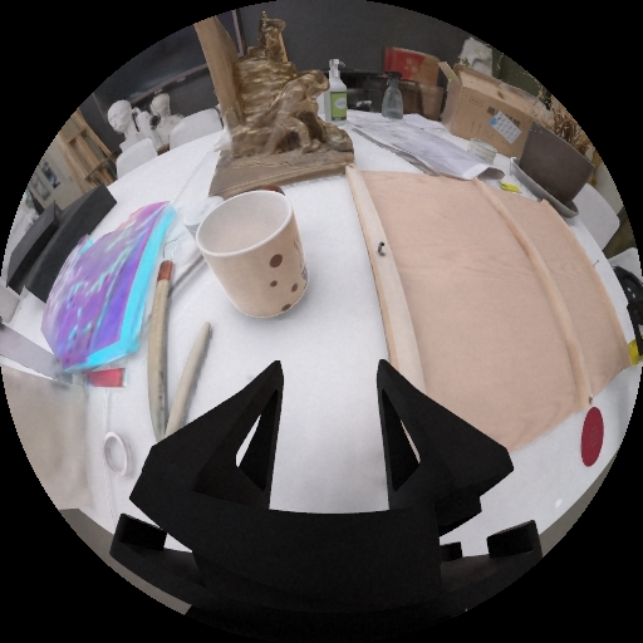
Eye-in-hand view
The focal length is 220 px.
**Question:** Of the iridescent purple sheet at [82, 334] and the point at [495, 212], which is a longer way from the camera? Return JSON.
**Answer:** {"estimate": "point at [495, 212]"}

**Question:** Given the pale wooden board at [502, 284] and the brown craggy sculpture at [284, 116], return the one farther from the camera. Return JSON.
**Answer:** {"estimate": "brown craggy sculpture"}

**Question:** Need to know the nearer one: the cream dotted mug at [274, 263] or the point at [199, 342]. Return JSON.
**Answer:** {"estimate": "cream dotted mug at [274, 263]"}

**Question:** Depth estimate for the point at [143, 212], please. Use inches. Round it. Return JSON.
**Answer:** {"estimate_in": 12}

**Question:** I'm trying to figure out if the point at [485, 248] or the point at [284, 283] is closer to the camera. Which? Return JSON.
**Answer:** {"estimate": "point at [284, 283]"}

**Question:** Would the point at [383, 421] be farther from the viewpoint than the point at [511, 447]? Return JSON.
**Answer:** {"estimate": false}

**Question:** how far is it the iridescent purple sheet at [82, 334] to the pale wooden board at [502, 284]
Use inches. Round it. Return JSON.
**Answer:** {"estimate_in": 23}

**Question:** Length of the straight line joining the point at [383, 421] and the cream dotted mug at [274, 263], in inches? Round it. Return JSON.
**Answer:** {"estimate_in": 5}

